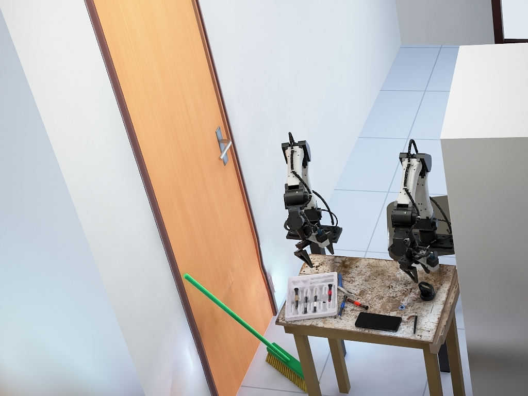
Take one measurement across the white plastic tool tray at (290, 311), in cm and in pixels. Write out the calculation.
Actual size ≈ 18.6 cm
Opposite edges: (286, 299), (336, 293)
Size in the image = √((336 − 286)² + (299 − 293)²) = 50 px
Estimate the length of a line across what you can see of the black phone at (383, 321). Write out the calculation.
Actual size ≈ 15.8 cm
Opposite edges: (356, 318), (400, 324)
Size in the image = √((400 − 356)² + (324 − 318)²) = 44 px
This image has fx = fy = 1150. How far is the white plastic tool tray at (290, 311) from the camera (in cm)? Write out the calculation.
Depth = focal length × actual size ÷ size in the image = 1150 × 18.6 ÷ 50 = 427.8 cm
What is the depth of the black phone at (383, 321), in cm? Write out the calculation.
Depth = focal length × actual size ÷ size in the image = 1150 × 15.8 ÷ 44 = 413.0 cm
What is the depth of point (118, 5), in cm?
376.7
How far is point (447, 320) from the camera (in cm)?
404.8
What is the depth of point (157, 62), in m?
4.045
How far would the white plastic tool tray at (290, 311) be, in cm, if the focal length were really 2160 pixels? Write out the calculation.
Depth = focal length × actual size ÷ size in the image = 2160 × 18.6 ÷ 50 = 803.5 cm
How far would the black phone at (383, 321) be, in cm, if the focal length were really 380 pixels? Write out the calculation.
Depth = focal length × actual size ÷ size in the image = 380 × 15.8 ÷ 44 = 136.5 cm
